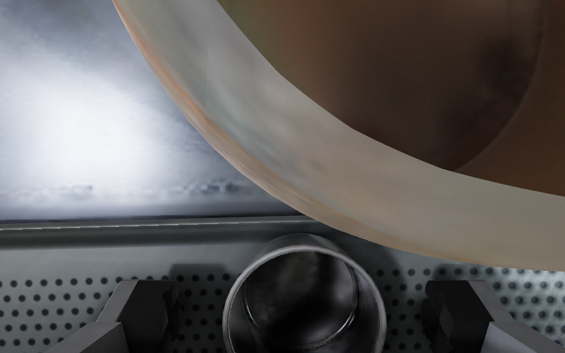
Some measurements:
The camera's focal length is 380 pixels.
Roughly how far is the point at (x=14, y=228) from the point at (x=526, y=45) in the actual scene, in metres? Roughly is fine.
0.16 m
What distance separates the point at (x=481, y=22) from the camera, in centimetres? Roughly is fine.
12 cm
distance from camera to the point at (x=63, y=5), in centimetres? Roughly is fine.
12 cm
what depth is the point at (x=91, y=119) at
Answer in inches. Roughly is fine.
5 in
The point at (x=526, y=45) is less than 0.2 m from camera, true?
yes
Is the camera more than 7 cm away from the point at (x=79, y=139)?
yes
